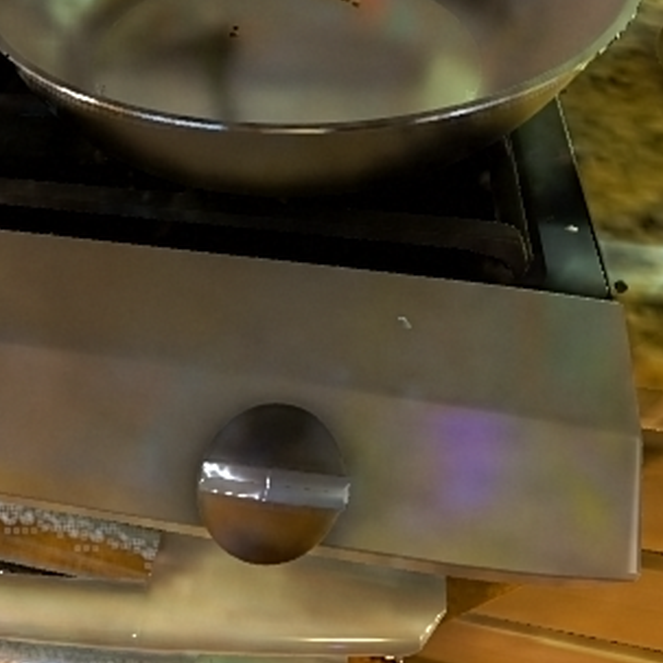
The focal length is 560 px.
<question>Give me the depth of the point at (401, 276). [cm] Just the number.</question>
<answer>21.8</answer>
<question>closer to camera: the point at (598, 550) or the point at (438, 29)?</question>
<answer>point at (598, 550)</answer>
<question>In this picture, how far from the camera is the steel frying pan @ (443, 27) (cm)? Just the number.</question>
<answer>30.1</answer>
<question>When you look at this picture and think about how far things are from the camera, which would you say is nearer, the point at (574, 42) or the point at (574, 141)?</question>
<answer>point at (574, 42)</answer>
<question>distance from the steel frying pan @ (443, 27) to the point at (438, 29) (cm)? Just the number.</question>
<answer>0.3</answer>
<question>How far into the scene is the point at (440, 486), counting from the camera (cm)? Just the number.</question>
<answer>19.5</answer>
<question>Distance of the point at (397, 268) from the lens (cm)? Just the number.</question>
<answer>27.1</answer>
